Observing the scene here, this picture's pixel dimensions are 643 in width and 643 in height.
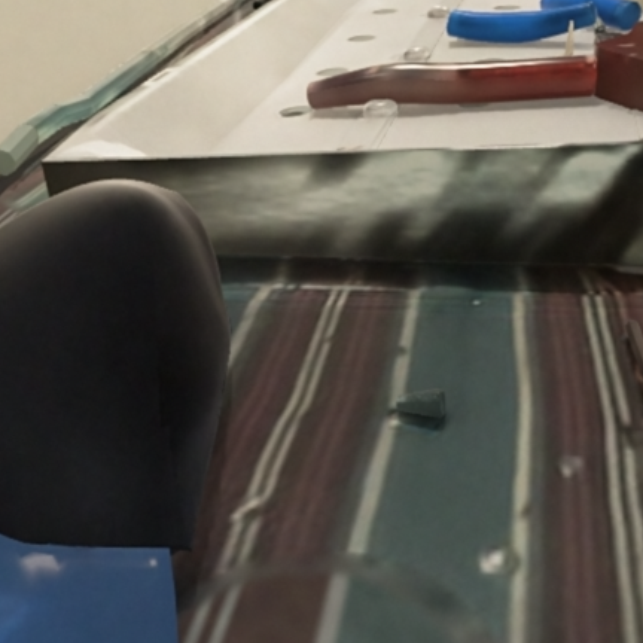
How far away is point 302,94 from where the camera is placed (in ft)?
1.532

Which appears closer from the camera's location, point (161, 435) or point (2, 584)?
point (2, 584)

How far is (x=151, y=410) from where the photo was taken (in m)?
0.182

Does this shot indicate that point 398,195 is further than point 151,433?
Yes

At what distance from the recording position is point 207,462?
191 millimetres

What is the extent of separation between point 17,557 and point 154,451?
0.038 meters

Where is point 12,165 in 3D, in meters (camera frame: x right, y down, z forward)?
(-0.138, -0.069, 0.409)

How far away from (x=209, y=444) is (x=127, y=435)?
25 millimetres

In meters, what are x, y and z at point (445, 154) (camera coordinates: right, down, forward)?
(0.037, -0.050, 0.286)

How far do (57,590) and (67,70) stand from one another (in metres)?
0.429

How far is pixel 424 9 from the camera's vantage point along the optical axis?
62.7cm

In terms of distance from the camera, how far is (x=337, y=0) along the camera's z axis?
643 millimetres

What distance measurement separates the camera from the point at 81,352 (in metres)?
0.180

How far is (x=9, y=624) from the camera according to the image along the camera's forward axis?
136 millimetres

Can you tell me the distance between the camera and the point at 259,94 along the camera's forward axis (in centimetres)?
46.5

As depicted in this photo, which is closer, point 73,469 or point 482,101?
point 73,469

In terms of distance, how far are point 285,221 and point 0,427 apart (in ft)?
0.525
